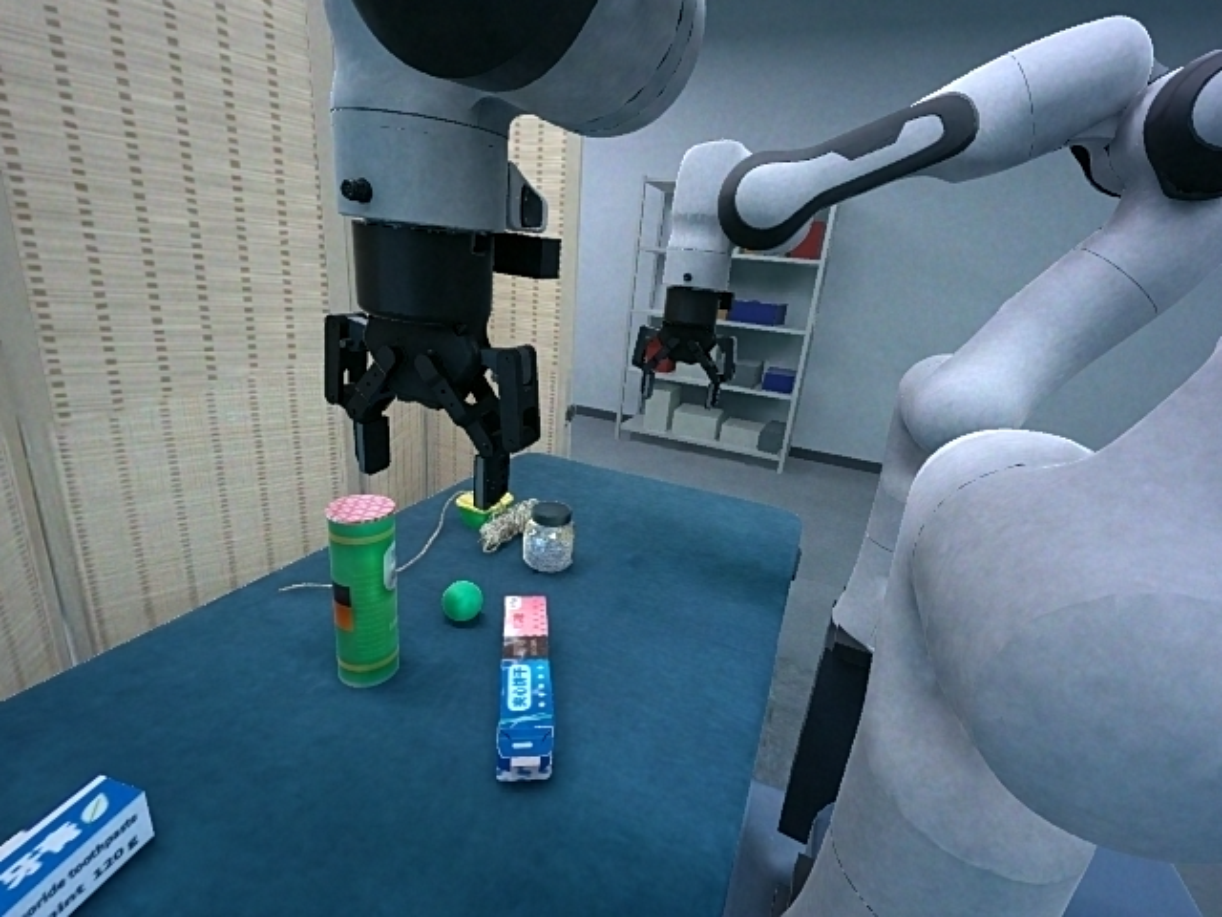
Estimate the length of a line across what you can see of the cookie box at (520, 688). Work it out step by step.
Actual span ~ 5.3 cm
Endpoints: (500, 688), (551, 688)
Span in the image = 551 - 500 = 51 px
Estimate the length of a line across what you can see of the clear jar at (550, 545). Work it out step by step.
Actual span ~ 7.9 cm
Endpoints: (523, 544), (574, 547)
Span in the image = sqrt((574 - 523)**2 + (547 - 544)**2) = 51 px
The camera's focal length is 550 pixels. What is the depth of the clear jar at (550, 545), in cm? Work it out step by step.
Depth = focal length * actual span / span in the image = 550 * 7.9 / 51 = 85.2 cm
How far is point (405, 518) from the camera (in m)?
1.018
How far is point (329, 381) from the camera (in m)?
0.357
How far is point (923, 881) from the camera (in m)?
0.270
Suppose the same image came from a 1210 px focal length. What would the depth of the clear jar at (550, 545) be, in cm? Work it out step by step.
Depth = focal length * actual span / span in the image = 1210 * 7.9 / 51 = 187.4 cm
